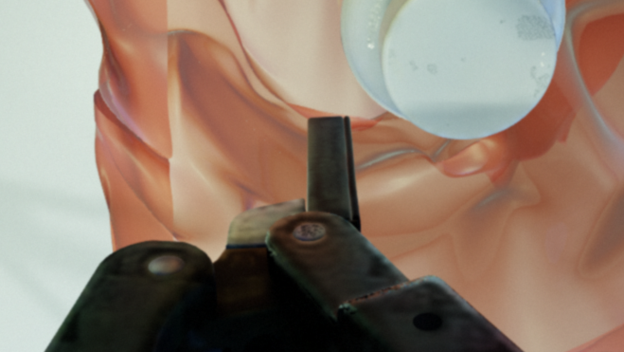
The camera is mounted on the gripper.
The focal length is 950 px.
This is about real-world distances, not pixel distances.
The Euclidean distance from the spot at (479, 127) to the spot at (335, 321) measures 12 centimeters.
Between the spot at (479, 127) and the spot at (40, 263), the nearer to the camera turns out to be the spot at (479, 127).
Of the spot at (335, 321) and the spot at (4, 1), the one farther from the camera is the spot at (4, 1).
